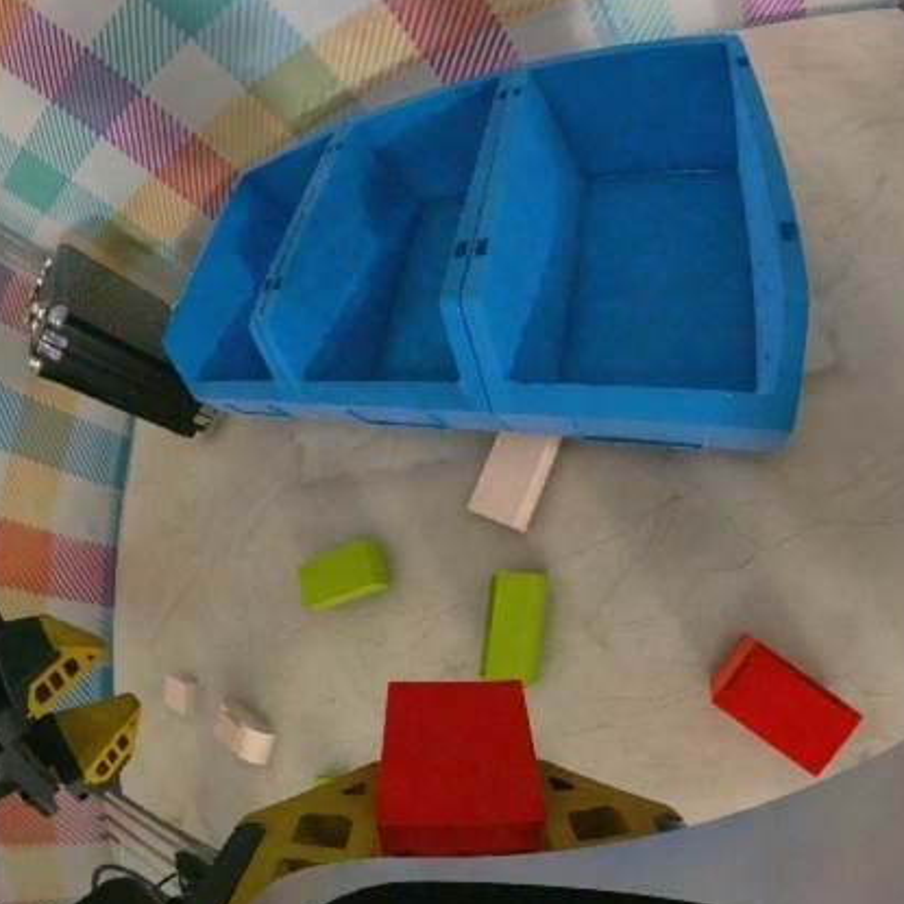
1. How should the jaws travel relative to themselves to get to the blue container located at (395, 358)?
39 millimeters left, 37 millimeters up, 315 millimeters forward
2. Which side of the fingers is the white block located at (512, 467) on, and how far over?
38 millimeters right
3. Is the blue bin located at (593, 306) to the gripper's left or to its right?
right
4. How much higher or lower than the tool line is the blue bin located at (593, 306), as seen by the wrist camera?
85 millimeters up
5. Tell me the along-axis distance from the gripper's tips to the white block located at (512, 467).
about 192 millimeters
